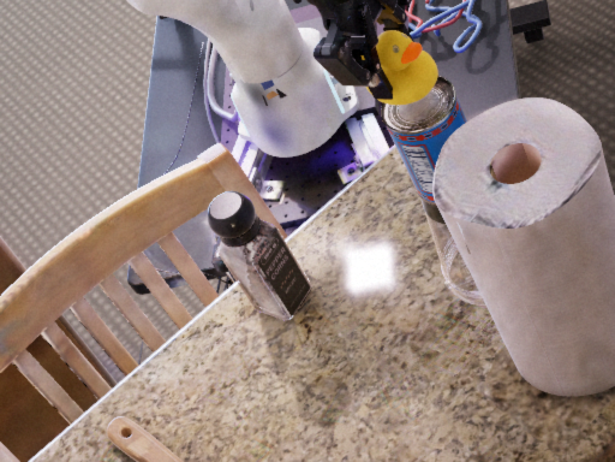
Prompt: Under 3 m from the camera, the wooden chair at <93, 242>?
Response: yes

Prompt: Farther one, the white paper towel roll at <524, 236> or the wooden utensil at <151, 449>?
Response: It would be the wooden utensil.

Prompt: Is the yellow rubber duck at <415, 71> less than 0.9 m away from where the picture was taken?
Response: no

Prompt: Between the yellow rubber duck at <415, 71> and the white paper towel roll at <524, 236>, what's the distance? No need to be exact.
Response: The distance is about 0.2 m.

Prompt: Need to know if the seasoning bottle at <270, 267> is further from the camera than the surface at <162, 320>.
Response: no

